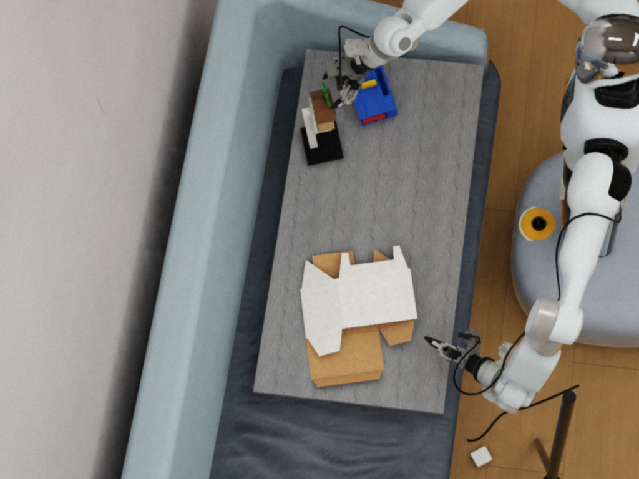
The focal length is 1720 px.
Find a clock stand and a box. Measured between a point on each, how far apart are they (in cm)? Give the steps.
Clock stand: at (319, 153), depth ≈ 469.1 cm
Box: at (335, 349), depth ≈ 447.4 cm
Gap across the image ≈ 52.3 cm
Depth gap = 469.1 − 447.4 = 21.7 cm
Straight-line distance = √(gap across the image² + depth gap²) = √(52.3² + 21.7²) = 56.6 cm
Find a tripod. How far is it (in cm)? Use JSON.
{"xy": [557, 453], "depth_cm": 401.7}
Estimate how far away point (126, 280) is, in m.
4.434
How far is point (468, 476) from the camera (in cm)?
494.0
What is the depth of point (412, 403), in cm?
444.1
